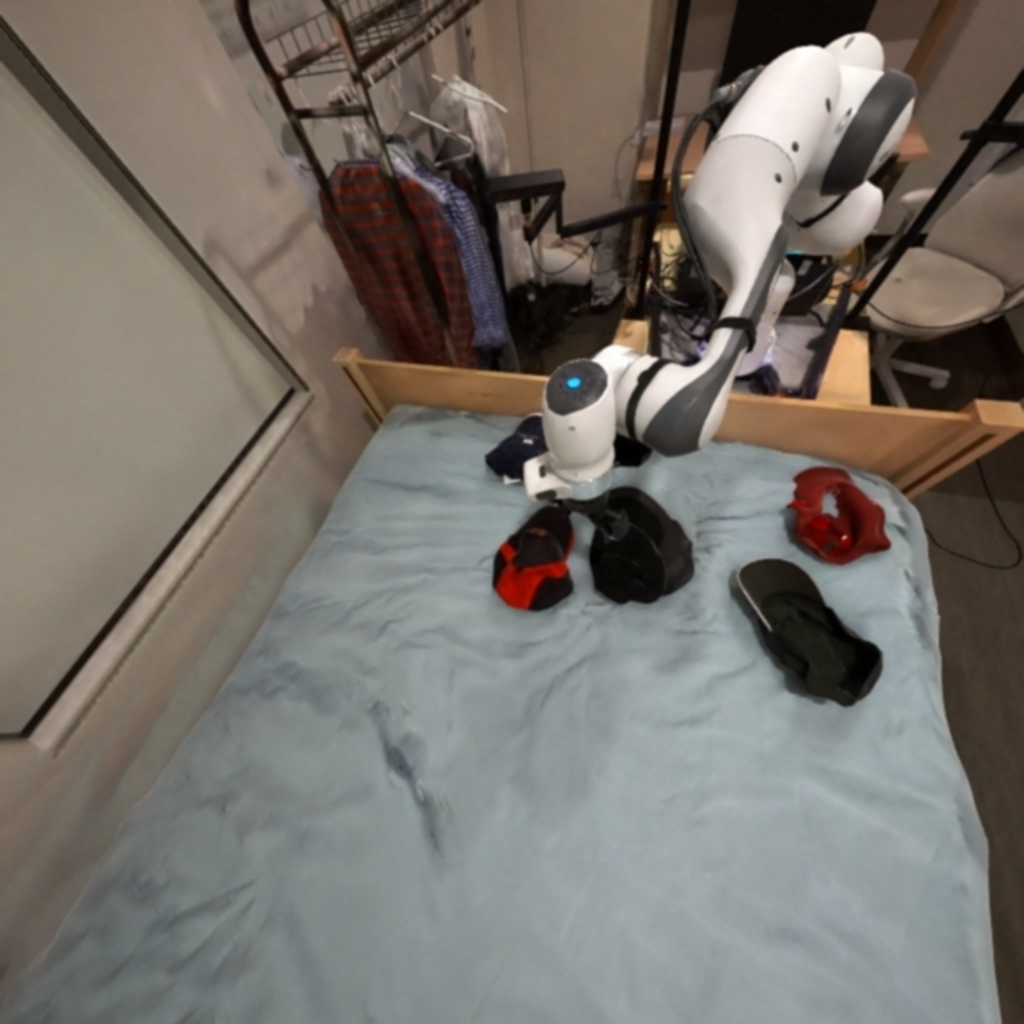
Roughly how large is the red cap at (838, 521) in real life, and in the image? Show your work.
Real span ~ 23.4 cm
Edge pixels: (820, 466), (852, 561)
Apparent span = sqrt((852 - 820)**2 + (561 - 466)**2) = 100 px
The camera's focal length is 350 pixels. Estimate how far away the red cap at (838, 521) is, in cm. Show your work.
Distance from the camera = focal length * real span / apparent span = 350 * 23.4 / 100 = 81.9 cm
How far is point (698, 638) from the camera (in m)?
0.736
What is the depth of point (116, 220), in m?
0.885
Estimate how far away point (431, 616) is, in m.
0.858
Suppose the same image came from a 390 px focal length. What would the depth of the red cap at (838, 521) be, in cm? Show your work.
Distance from the camera = focal length * real span / apparent span = 390 * 23.4 / 100 = 91.3 cm
